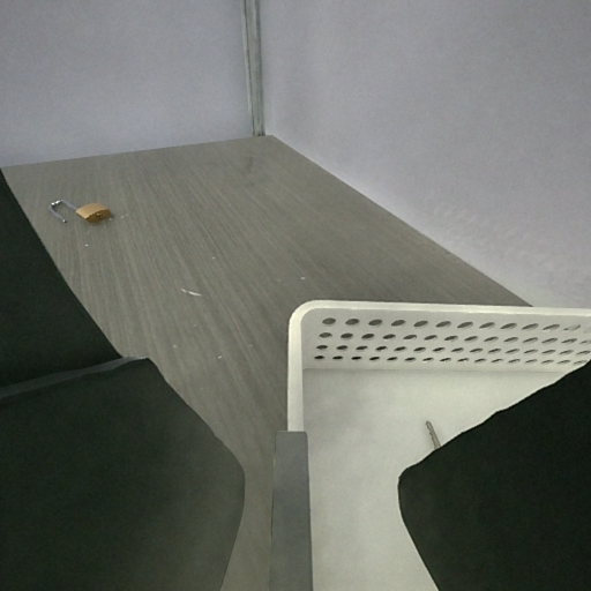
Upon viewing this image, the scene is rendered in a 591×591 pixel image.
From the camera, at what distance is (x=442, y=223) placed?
33.0 cm

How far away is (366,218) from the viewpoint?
34.4cm

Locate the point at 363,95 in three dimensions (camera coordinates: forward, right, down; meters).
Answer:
(0.353, 0.110, -0.325)

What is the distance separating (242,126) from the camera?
61.5cm

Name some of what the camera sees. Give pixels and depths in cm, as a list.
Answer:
- brass padlock (97, 209): 29.0 cm

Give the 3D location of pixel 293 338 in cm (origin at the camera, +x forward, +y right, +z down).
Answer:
(11.3, -0.1, 2.2)

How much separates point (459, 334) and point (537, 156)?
0.236 metres

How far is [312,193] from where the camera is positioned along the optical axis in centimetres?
38.4

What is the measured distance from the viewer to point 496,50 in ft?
0.728

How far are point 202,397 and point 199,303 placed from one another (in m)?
0.094

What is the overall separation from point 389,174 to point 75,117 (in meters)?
0.630

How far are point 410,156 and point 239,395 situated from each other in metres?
0.397

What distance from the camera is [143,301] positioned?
0.722 ft

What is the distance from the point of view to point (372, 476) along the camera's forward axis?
14.4cm

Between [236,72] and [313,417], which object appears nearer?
[313,417]

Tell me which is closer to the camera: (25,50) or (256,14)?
(25,50)

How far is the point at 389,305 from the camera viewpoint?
0.130 metres

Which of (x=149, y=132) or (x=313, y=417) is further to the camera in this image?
(x=149, y=132)
